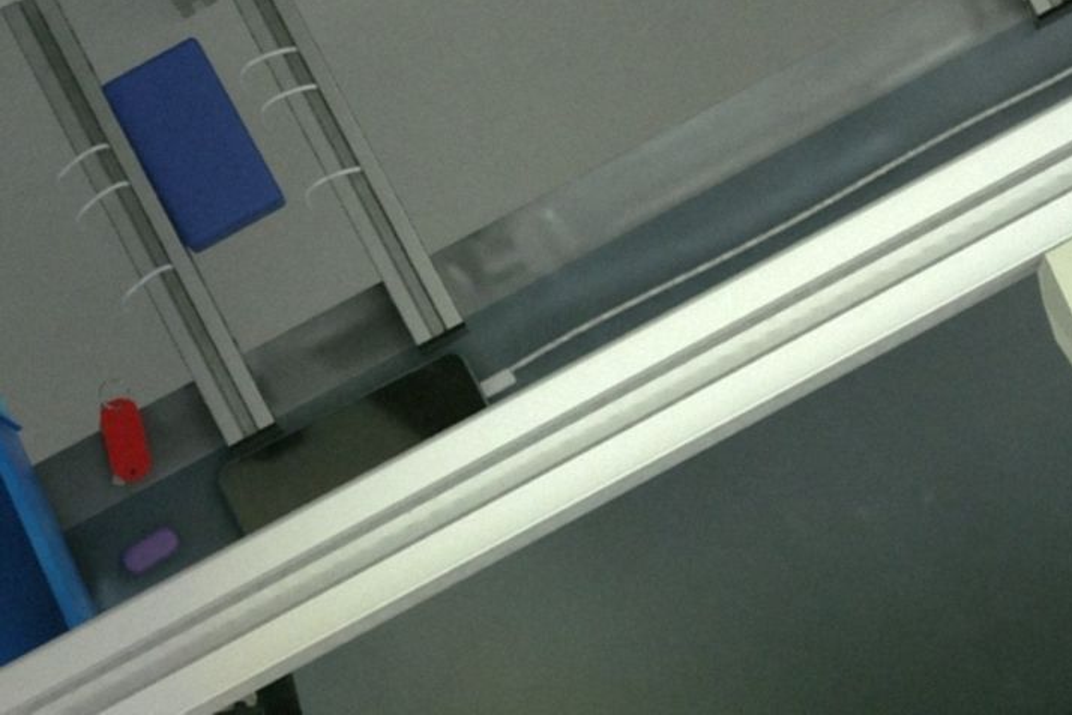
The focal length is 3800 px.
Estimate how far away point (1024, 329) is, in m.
2.182
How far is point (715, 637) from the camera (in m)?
2.155
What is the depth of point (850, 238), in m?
1.183
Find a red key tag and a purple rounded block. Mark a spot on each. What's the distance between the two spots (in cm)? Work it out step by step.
Red key tag: at (122, 449), depth ≈ 216.7 cm
Purple rounded block: at (162, 541), depth ≈ 215.6 cm
Offset in the image plane ≈ 5.7 cm
Depth offset = 216.7 − 215.6 = 1.1 cm
Straight-line distance = √(offset in the image plane² + depth offset²) = √(5.7² + 1.1²) = 5.8 cm
